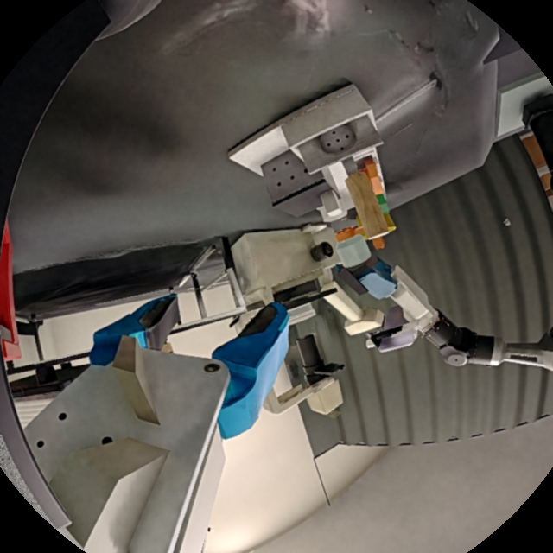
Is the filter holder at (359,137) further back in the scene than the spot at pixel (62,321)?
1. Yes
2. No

2

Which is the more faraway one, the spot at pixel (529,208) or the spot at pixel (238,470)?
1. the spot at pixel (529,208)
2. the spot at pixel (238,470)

2

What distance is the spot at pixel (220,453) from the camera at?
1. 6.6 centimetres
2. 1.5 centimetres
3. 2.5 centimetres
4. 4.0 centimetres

1

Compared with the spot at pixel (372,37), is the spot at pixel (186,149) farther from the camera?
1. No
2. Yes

2

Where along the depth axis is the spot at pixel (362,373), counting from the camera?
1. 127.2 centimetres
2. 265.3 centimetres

1

